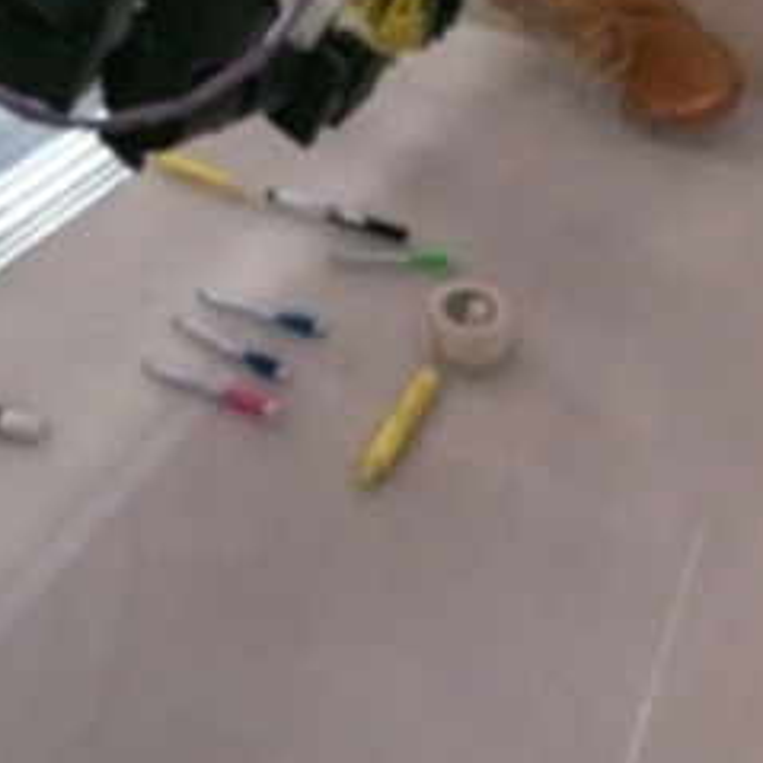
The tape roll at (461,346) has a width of 3 inches.
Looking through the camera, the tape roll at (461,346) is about 25 inches away.
